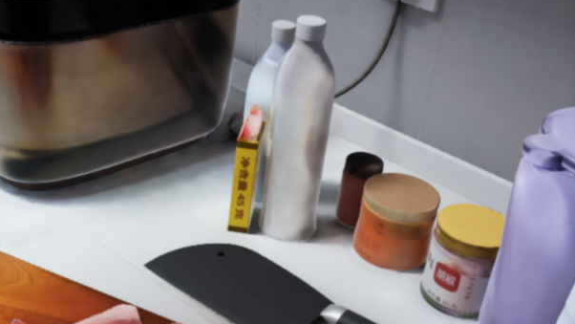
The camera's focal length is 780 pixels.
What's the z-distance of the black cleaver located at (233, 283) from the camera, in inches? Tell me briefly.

Looks like 31.0 inches.

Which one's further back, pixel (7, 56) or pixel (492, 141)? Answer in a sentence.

The more distant is pixel (492, 141).

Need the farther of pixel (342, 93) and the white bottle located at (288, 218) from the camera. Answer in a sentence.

That's pixel (342, 93).

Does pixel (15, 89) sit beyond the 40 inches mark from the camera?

no

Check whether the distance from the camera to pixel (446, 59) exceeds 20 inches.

yes

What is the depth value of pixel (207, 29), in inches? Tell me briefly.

Looks like 36.8 inches.

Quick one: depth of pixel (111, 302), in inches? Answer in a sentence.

I'd estimate 28.2 inches.

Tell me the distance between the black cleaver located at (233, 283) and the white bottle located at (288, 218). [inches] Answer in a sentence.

I get 4.3 inches.

